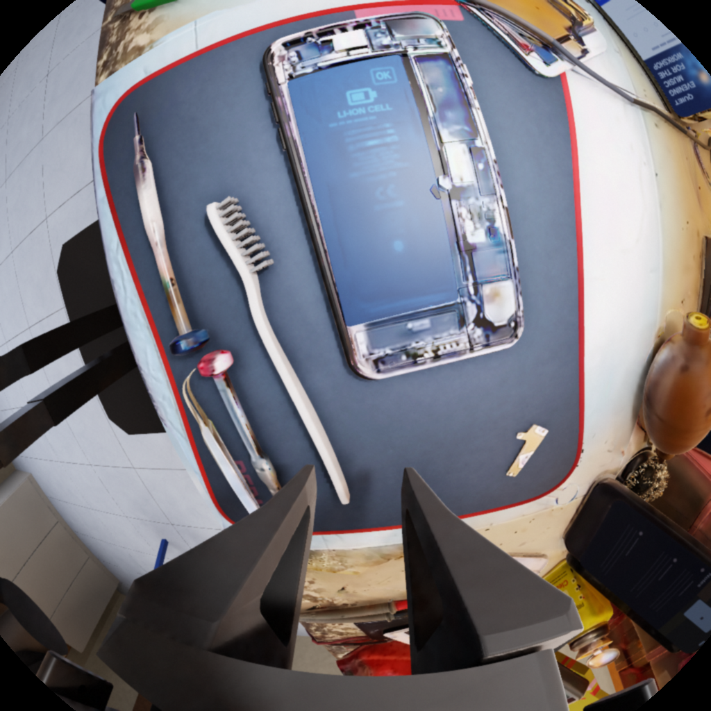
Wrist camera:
the blue capped screwdriver at [180, 344] range from camera = 12 cm
closest to lens, pixel [160, 375] or the red capped screwdriver at [222, 359] = the red capped screwdriver at [222, 359]
depth reading for the opened phone at [352, 110] = 9 cm
the white toothbrush at [218, 222] range from camera = 10 cm
the black phone at [629, 526] distance from viewpoint = 13 cm
camera proximity pixel [216, 138] vs pixel [282, 480] = pixel [216, 138]
distance the blue capped screwdriver at [180, 344] to the tan flex cable at [534, 435] = 18 cm
